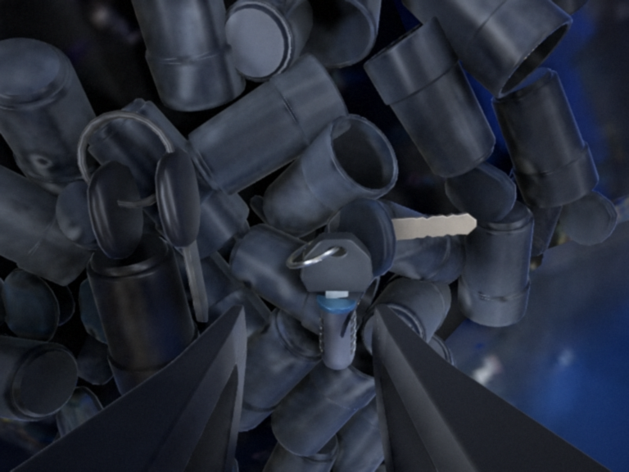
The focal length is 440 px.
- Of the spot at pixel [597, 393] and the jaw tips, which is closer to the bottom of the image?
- the spot at pixel [597, 393]
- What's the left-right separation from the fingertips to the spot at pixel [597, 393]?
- right 4.5 inches
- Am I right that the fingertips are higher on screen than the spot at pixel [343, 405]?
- yes
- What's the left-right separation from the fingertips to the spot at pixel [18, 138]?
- left 2.8 inches
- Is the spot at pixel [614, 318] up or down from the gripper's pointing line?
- down
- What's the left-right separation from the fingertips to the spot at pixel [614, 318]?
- right 5.3 inches
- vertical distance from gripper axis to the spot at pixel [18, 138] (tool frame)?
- up 1.7 inches
